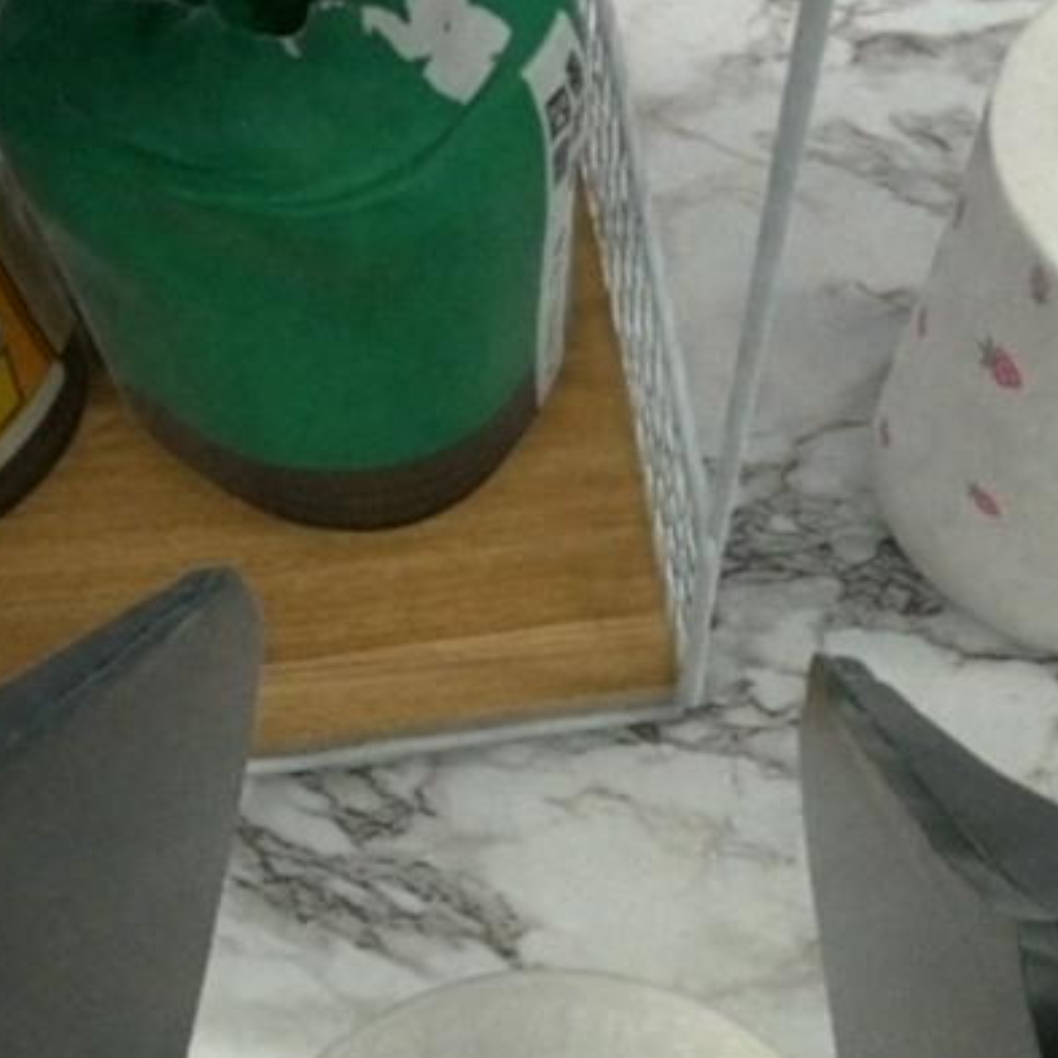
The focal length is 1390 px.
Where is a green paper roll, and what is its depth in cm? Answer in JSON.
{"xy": [211, 165], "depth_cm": 24.2}
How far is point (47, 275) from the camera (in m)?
0.34
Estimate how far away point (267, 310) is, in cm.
27.0
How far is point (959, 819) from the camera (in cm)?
9.8
